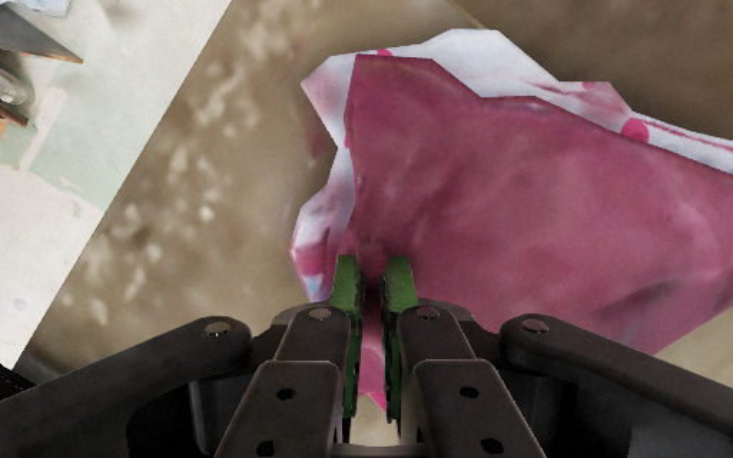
> What's the distance to pixel <358, 143> from the camera position?
[A] 2 centimetres
[B] 13 centimetres
[C] 4 centimetres
[D] 7 centimetres
B
> Is pixel <321, 132> set back farther from the camera than pixel <610, 448>?
[A] No
[B] Yes
B
> In this picture, how far from the camera is pixel <430, 85>?
[A] 12 centimetres
[B] 21 centimetres
[C] 7 centimetres
[D] 4 centimetres
A
